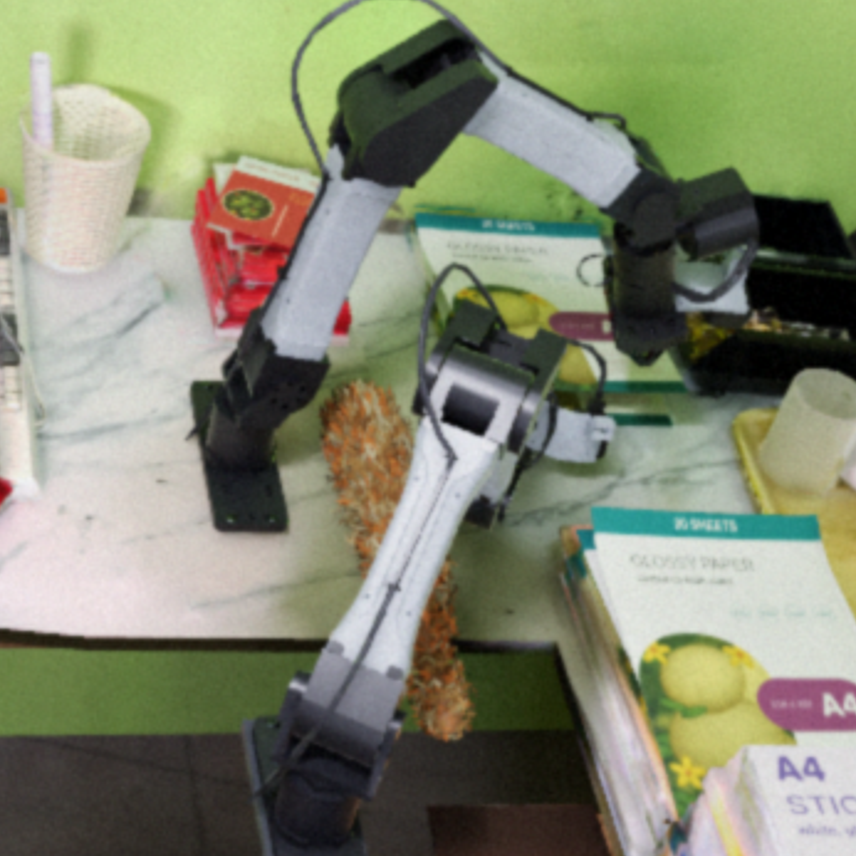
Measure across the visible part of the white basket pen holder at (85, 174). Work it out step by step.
Real size: about 18.8 cm
Edge pixels: (85, 89), (85, 273)
Size in the image = 273 - 89 = 184 px
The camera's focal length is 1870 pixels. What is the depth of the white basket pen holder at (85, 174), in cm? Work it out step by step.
Depth = focal length * real size / size in the image = 1870 * 18.8 / 184 = 191.1 cm
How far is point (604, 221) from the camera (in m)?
2.141
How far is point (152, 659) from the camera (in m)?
2.538
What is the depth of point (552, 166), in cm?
157.9
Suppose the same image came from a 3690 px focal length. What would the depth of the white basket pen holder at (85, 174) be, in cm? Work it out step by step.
Depth = focal length * real size / size in the image = 3690 * 18.8 / 184 = 377.0 cm
